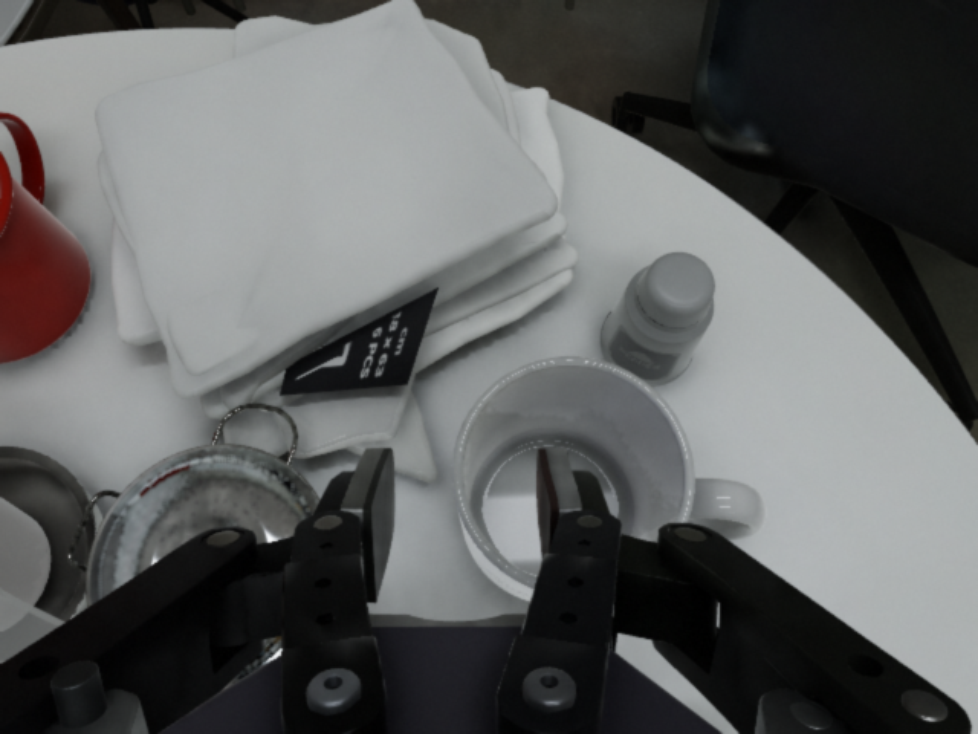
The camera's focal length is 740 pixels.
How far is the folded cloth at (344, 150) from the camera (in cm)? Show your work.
Actual size: about 16.2 cm
Opposite edges: (134, 255), (472, 87)
Size in the image = sqrt((472 - 134)^2 + (255 - 87)^2) = 377 px
Depth = focal length * actual size / size in the image = 740 * 16.2 / 377 = 31.8 cm
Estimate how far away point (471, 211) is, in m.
0.302
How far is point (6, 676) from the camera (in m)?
0.101
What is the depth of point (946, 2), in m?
0.720
